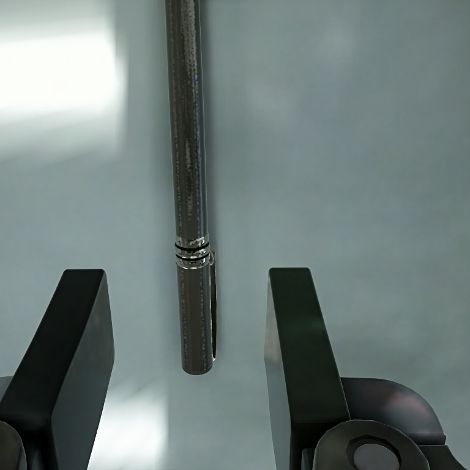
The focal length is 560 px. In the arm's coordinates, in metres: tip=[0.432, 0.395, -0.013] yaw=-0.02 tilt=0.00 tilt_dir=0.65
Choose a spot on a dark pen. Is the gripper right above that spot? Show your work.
Dark pen: at (191, 217)
Going straight down, the gripper lands at: (198, 190)
Gap right in the picture ~ -0.002 m
Gap up in the picture ~ -0.008 m
Picture right, in the arm's axes = (cos(yaw), sin(yaw)) = (cos(-0.02), sin(-0.02)) = (1.000, -0.020)
Picture up, in the arm's axes = (-sin(yaw), cos(yaw)) = (0.020, 1.000)
Move = gap right * picture right + gap up * picture up = -0.002 * (1.000, -0.020) + (-0.008) * (0.020, 1.000) = (-0.002, -0.008) m
Goal = tip + move = (0.432, 0.395) + (-0.002, -0.008) = (0.430, 0.387) m
Distance to move = sqrt((-0.002)**2 + (-0.008)**2) = 0.008 m
Lined up (within 0.02 m)? 0.008 < 0.02, so yes
